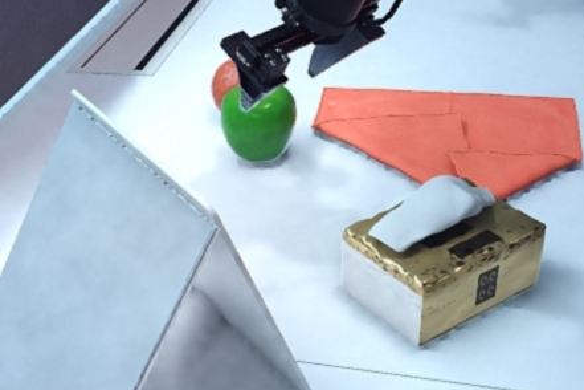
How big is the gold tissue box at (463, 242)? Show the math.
Actual span ≈ 14.7 cm
Endpoints: (361, 302), (520, 210)
Span in pixels = √((520 − 361)² + (302 − 210)²) = 184 px
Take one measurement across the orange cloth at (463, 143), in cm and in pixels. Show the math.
Actual span ≈ 25.5 cm
Endpoints: (332, 136), (582, 151)
Span in pixels = √((582 − 332)² + (151 − 136)²) = 250 px
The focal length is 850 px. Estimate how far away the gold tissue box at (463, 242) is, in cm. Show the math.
Depth = focal length × actual span / span in pixels = 850 × 14.7 / 184 = 67.9 cm
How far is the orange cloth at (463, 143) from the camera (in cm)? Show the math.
Depth = focal length × actual span / span in pixels = 850 × 25.5 / 250 = 86.7 cm
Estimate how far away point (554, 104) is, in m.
0.962
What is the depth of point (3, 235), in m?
0.843
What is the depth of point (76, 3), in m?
1.190
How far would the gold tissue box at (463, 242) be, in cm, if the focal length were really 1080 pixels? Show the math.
Depth = focal length × actual span / span in pixels = 1080 × 14.7 / 184 = 86.3 cm
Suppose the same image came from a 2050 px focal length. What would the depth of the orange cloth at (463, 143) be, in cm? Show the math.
Depth = focal length × actual span / span in pixels = 2050 × 25.5 / 250 = 209.1 cm
